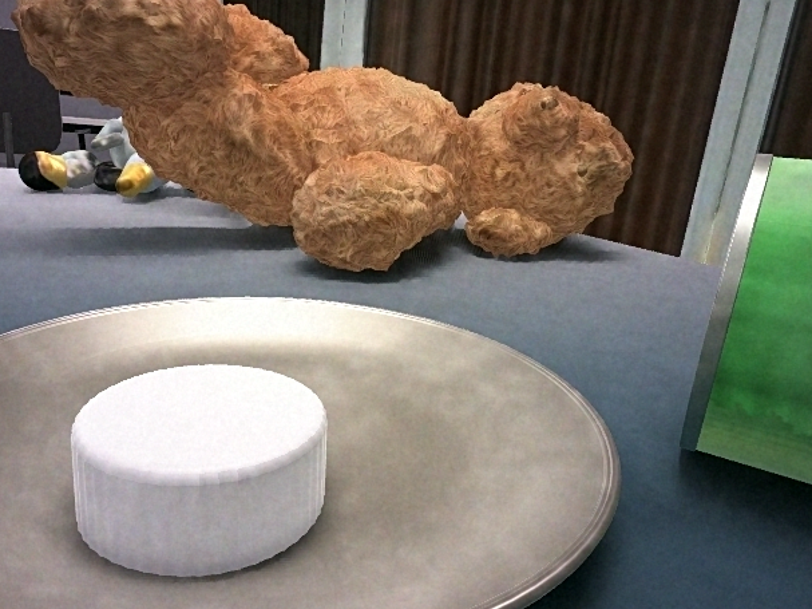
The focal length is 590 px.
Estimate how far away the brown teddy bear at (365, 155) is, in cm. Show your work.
Physical span ≈ 29.7 cm
Endpoints: (40, 71), (597, 216)
Apparent span = √((597 - 40)² + (216 - 71)²) = 576 px
Depth = focal length · physical span / apparent span = 590 · 29.7 / 576 = 30.4 cm
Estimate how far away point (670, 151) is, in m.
0.54
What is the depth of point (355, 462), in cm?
11.6
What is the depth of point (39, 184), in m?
0.45
